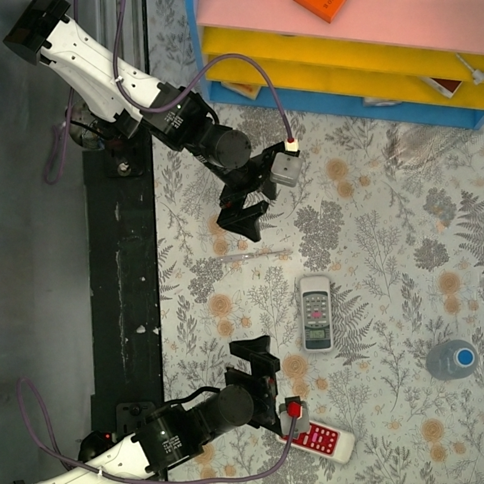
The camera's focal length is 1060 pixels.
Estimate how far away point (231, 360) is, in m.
1.880
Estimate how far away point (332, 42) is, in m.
1.678
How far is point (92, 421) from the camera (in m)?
1.868
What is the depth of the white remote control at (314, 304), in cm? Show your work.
Actual size: about 13.6 cm
Edge pixels: (313, 276), (318, 352)
Apparent size = sqrt((318 - 313)^2 + (352 - 276)^2) = 76 px
Depth = focal length * actual size / apparent size = 1060 * 13.6 / 76 = 189.7 cm
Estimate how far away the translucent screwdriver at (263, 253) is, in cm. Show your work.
Actual size: about 13.4 cm
Edge pixels: (217, 260), (291, 250)
Apparent size = sqrt((291 - 217)^2 + (260 - 250)^2) = 75 px
Depth = focal length * actual size / apparent size = 1060 * 13.4 / 75 = 189.4 cm
